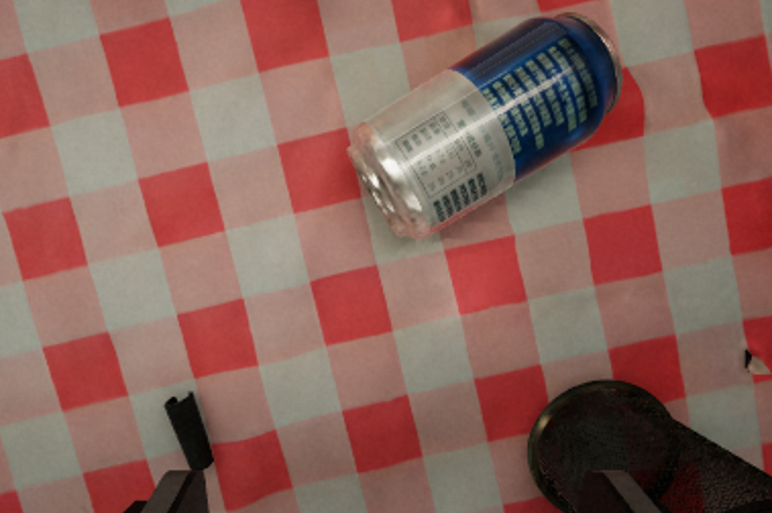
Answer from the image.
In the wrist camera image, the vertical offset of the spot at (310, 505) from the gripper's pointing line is 13.4 cm down.
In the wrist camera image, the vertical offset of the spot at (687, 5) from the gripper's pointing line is 15.6 cm up.
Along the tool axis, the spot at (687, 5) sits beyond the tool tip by 16.2 cm.
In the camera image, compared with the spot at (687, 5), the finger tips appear lower.
